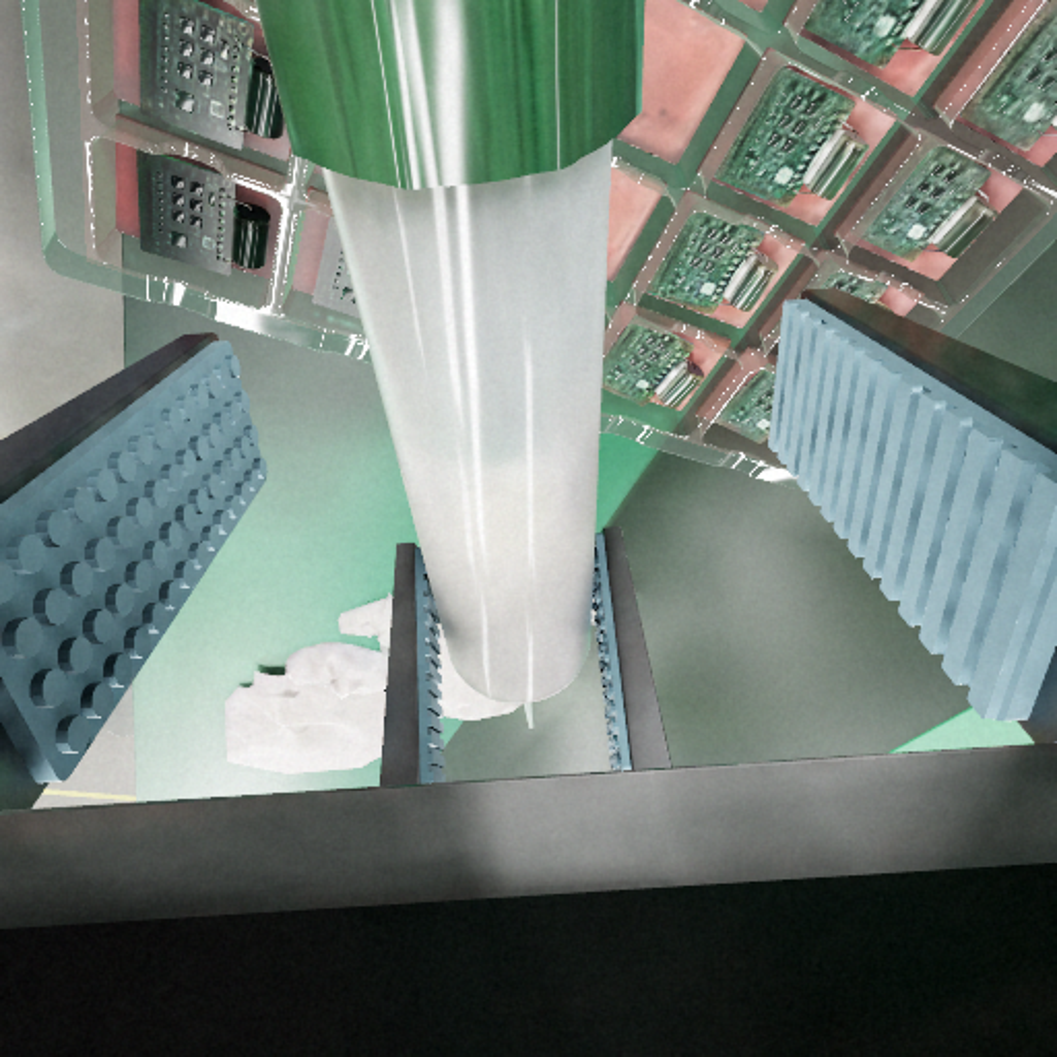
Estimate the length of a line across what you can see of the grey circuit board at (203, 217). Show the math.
Real span ≈ 6.1 cm
Edge pixels: (138, 198), (267, 236)
Apparent span = √((267 − 138)² + (236 − 198)²) = 134 px
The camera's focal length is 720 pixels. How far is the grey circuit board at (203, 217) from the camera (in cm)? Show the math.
Depth = focal length × real span / apparent span = 720 × 6.1 / 134 = 32.8 cm
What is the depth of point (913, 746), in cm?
93.3
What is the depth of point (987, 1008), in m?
0.021
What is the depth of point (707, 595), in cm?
64.7
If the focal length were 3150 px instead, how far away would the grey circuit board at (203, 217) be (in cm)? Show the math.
Depth = focal length × real span / apparent span = 3150 × 6.1 / 134 = 143.4 cm
